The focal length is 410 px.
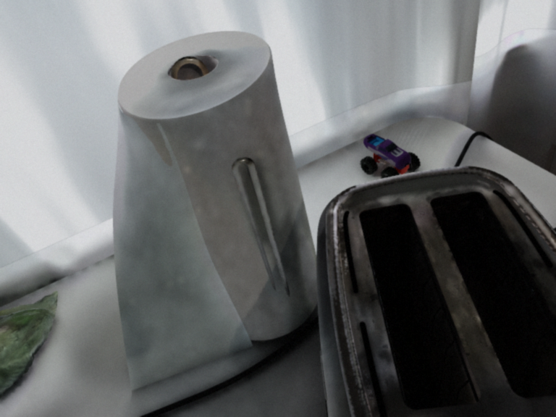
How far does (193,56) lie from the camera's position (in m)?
0.303

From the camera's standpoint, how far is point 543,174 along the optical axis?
0.524 m

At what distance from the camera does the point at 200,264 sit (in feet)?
1.123

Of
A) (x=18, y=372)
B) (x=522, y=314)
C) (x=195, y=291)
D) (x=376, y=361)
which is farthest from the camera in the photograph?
(x=18, y=372)

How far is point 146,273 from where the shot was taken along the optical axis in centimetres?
37.2

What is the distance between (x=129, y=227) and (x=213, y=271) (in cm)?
8.0

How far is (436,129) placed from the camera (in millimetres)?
637

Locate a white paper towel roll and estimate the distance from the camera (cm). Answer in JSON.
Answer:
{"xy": [185, 287], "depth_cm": 36.9}

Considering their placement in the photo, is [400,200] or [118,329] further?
[118,329]

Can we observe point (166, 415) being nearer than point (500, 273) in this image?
No

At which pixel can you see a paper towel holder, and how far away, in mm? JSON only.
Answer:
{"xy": [239, 179], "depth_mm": 281}

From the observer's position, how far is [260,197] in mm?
298

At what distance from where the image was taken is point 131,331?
1.341ft

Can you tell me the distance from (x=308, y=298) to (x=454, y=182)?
0.192m

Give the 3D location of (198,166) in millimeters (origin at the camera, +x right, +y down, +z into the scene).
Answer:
(-52, -28, 271)

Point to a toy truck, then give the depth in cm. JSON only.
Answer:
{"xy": [379, 145], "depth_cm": 56.0}

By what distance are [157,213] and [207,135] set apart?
9.2cm

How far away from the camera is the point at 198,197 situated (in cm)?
28.9

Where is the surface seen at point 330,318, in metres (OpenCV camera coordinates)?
(0.031, 0.064, 0.239)

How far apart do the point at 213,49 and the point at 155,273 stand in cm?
19.7
